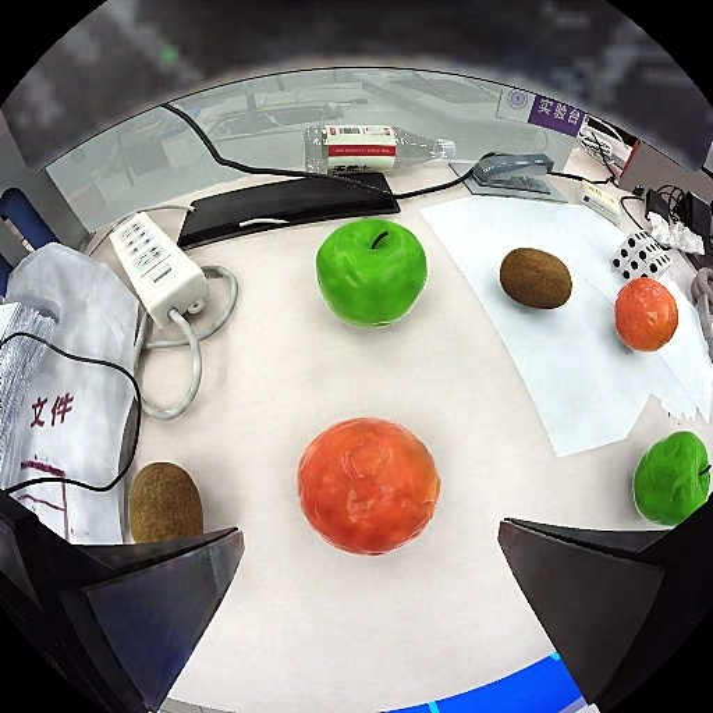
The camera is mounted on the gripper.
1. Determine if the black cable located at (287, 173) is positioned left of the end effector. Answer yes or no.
Yes.
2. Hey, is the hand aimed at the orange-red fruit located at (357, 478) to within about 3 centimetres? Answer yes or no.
Yes.
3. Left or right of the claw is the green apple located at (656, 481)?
Right.
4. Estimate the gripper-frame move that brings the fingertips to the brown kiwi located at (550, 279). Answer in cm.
15.7 centimetres right, 13.5 centimetres up, 10.7 centimetres forward.
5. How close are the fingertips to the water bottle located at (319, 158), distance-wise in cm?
Approx. 36.1 centimetres.
